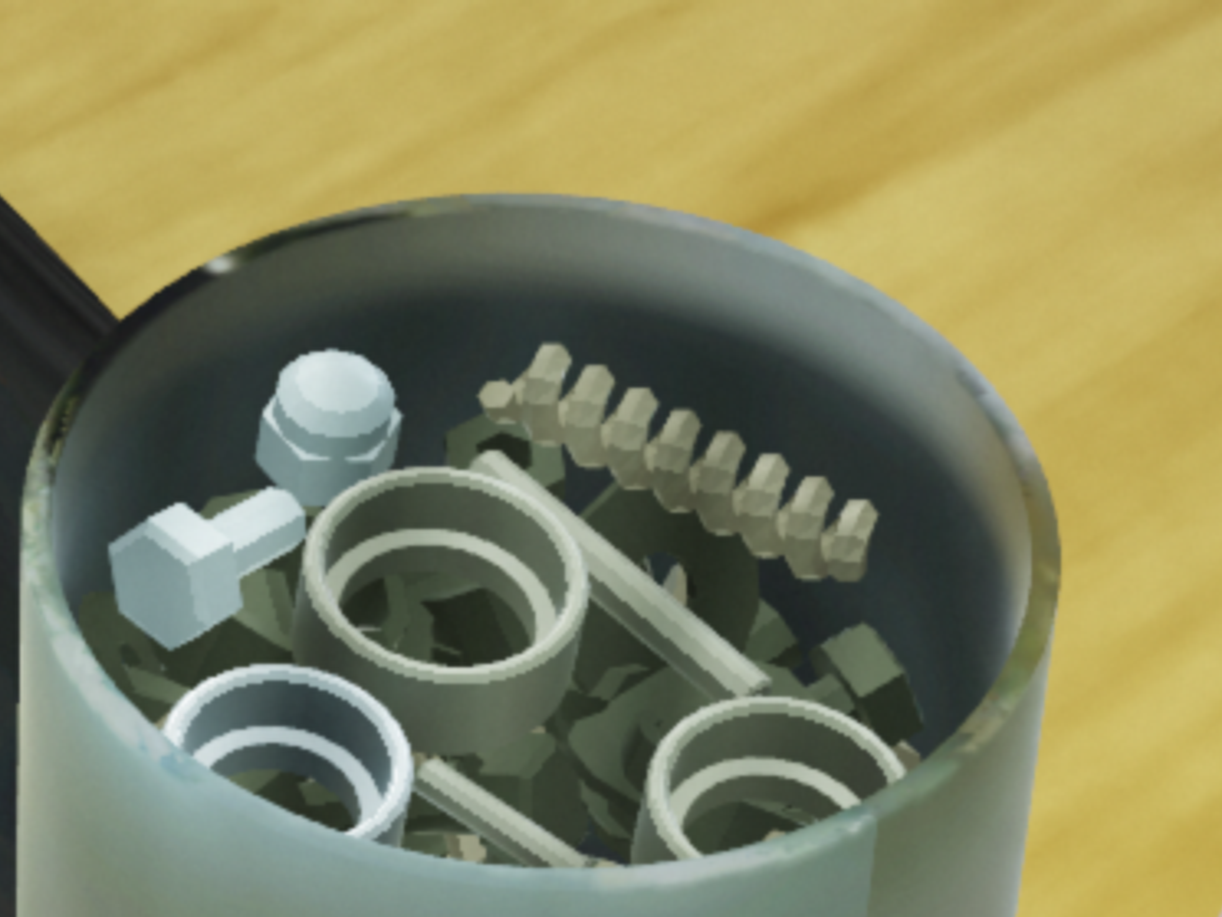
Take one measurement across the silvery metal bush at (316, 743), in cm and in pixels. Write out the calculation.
Physical size ≈ 2.5 cm
Edges: (194, 687), (410, 786)
Apparent size = √((410 - 194)² + (786 - 687)²) = 238 px
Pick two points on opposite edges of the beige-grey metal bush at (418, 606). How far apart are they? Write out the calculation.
Physical size ≈ 3.0 cm
Edges: (299, 583), (580, 639)
Apparent size = √((580 - 299)² + (639 - 583)²) = 287 px
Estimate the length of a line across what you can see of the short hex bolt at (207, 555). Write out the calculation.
Physical size ≈ 2.3 cm
Edges: (118, 611), (295, 501)
Apparent size = √((295 - 118)² + (611 - 501)²) = 208 px
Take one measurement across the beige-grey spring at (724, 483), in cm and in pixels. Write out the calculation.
Physical size ≈ 4.2 cm
Edges: (519, 378), (866, 556)
Apparent size = √((866 - 519)² + (556 - 378)²) = 390 px
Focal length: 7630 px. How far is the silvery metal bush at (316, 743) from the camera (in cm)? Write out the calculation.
Distance from the camera = focal length × physical size / apparent size = 7630 × 2.5 / 238 = 80.1 cm
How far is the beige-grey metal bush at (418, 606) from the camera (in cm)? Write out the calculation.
Distance from the camera = focal length × physical size / apparent size = 7630 × 3.0 / 287 = 79.8 cm
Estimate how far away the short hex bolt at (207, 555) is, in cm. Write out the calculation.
Distance from the camera = focal length × physical size / apparent size = 7630 × 2.3 / 208 = 84.4 cm
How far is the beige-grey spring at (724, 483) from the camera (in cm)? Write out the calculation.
Distance from the camera = focal length × physical size / apparent size = 7630 × 4.2 / 390 = 82.2 cm
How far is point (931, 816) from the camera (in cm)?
75.7
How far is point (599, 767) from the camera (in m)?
0.80
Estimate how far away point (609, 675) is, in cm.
82.1
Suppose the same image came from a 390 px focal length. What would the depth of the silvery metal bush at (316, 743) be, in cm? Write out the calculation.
Distance from the camera = focal length × physical size / apparent size = 390 × 2.5 / 238 = 4.1 cm
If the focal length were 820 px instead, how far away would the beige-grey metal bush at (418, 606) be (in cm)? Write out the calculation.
Distance from the camera = focal length × physical size / apparent size = 820 × 3.0 / 287 = 8.6 cm
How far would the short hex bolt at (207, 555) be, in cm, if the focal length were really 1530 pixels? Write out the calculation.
Distance from the camera = focal length × physical size / apparent size = 1530 × 2.3 / 208 = 16.9 cm
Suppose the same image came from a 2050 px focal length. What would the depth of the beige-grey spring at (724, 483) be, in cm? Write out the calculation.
Distance from the camera = focal length × physical size / apparent size = 2050 × 4.2 / 390 = 22.1 cm
